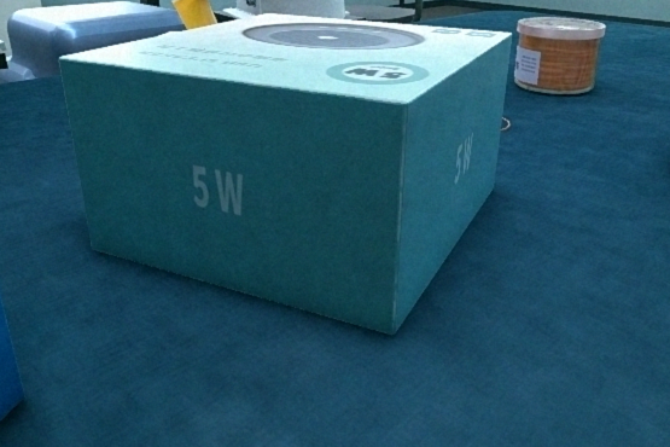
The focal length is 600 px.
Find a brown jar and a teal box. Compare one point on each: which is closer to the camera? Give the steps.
Brown jar: at (534, 54), depth: about 57.7 cm
Teal box: at (252, 150), depth: about 23.0 cm
Depths: 23.0 < 57.7
Closer to the camera: teal box
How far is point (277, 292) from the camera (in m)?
0.25
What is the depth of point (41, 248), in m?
0.30
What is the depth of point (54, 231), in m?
0.31
